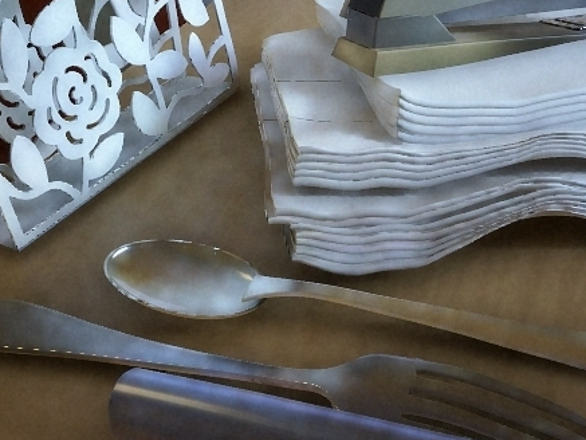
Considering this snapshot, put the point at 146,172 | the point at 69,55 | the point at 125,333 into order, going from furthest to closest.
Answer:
the point at 146,172 → the point at 69,55 → the point at 125,333

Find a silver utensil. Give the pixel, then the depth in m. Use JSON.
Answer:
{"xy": [364, 378], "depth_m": 0.208}

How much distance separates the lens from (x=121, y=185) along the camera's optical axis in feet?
1.105

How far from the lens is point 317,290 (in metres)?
0.243

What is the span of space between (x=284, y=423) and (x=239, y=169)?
0.174 metres

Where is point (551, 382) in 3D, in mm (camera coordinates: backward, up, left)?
(-217, -46, -73)

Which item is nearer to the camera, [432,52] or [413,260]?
[413,260]

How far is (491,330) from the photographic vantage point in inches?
8.99

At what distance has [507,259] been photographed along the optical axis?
0.868 ft

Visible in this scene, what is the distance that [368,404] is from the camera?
0.201m

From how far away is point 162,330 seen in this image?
0.832 feet

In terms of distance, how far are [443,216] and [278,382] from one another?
0.084 m

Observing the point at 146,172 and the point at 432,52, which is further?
the point at 146,172

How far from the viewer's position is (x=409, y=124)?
0.891 ft

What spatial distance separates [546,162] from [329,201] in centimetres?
8.1

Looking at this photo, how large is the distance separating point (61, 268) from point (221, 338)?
3.18 inches

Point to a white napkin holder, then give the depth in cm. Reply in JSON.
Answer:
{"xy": [117, 149], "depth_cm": 33.4}

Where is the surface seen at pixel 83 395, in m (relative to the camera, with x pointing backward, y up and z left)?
(-0.233, -0.054, 0.065)

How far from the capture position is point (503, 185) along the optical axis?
0.253 meters

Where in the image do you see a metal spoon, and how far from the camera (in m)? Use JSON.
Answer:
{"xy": [156, 275], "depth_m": 0.271}
